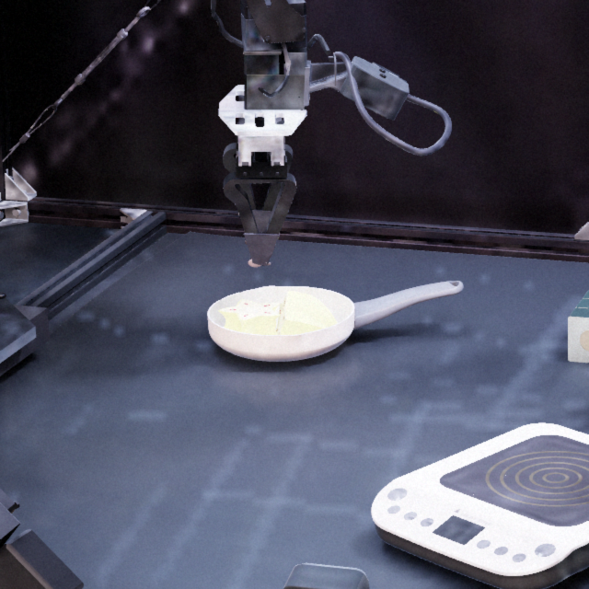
depth from camera for the point at column 101, row 329
No need to be exact.
Answer:
about 195 centimetres
Find the distance between the point at column 1, row 410 and the white pan at column 356, row 312. No need to be exact.
Answer:
about 29 centimetres
What distance separates the white pan at column 356, row 312 from the camera? No need to be exact.
Answer:
about 189 centimetres
How far would I have to move to get from the point at column 101, row 329 to the point at column 136, row 382 in a straight line? No need to be exact.
Answer:
about 13 centimetres
